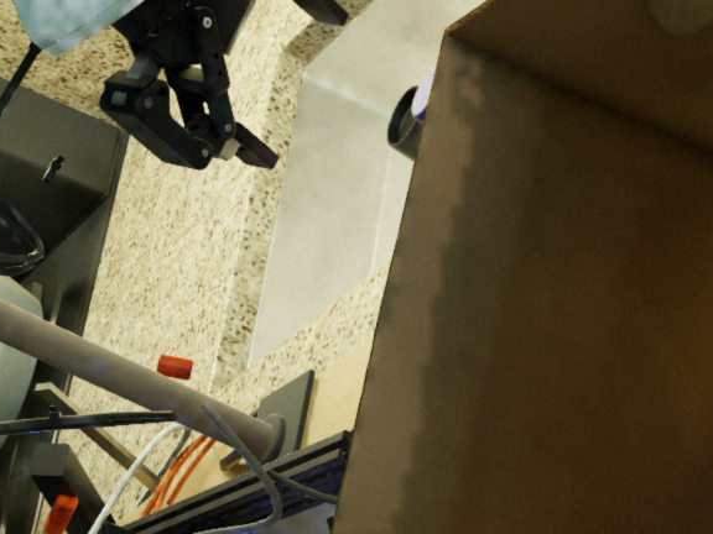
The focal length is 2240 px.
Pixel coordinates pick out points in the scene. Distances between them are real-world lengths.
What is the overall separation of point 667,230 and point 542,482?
0.16 m

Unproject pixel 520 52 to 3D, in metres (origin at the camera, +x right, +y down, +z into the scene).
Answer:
(0.083, -0.108, 1.132)

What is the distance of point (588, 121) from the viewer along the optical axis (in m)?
1.16

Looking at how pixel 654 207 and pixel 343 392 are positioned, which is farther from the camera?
pixel 343 392

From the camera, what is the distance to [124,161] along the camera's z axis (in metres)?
2.54

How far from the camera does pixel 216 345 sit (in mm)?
2039

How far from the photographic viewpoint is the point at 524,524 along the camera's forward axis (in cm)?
107.5

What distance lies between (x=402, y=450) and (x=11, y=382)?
4.754 ft

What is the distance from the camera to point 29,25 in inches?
38.17

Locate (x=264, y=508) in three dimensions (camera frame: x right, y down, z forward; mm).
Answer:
(-64, 167, 1553)

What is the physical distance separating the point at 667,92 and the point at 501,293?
0.14 meters

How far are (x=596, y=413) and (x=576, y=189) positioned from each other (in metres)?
0.12

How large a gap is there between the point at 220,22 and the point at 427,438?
0.22 metres

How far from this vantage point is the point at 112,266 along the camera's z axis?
2.42 m

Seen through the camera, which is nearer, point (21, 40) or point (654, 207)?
point (654, 207)

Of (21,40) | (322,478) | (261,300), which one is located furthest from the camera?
(21,40)

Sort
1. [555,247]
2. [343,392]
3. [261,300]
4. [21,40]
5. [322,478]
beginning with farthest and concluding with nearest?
[21,40] > [261,300] > [343,392] > [322,478] > [555,247]

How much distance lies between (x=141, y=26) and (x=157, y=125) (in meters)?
0.05

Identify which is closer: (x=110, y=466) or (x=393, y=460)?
(x=393, y=460)

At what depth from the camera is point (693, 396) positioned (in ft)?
3.75

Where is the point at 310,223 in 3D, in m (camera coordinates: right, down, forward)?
(-0.044, -0.042, 2.141)

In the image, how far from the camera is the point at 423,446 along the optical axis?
1.06m

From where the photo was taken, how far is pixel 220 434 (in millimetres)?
1631
